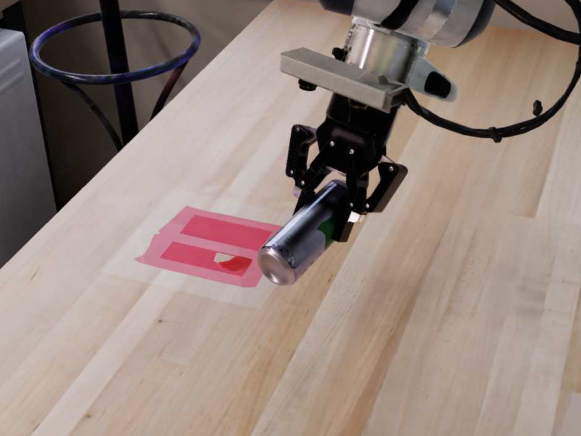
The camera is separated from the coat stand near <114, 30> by 1.7 m.
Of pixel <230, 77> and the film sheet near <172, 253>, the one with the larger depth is pixel <230, 77>.
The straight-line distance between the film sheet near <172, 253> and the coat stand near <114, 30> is 0.7 m.
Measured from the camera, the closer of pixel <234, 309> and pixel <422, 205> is pixel <234, 309>.
